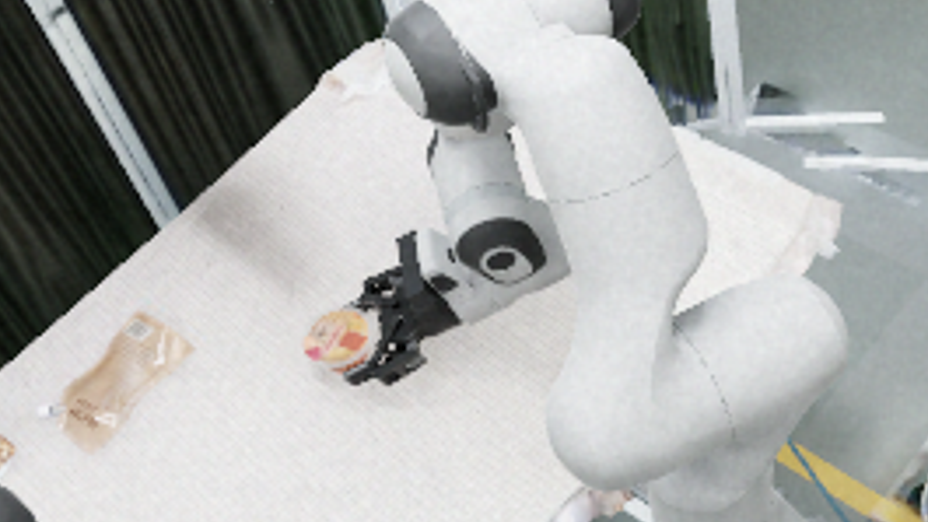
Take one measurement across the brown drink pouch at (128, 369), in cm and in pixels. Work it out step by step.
Physical size ≈ 18.5 cm
Edges: (67, 437), (168, 326)
Size in the image = √((168 − 67)² + (437 − 326)²) = 150 px
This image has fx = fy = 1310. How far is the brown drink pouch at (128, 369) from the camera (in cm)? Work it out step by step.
Distance = focal length × physical size ÷ size in the image = 1310 × 18.5 ÷ 150 = 161.6 cm
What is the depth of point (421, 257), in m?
1.452
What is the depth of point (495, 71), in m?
1.004
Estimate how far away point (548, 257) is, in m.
1.424
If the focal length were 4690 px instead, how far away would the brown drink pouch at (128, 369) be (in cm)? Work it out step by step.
Distance = focal length × physical size ÷ size in the image = 4690 × 18.5 ÷ 150 = 578.4 cm
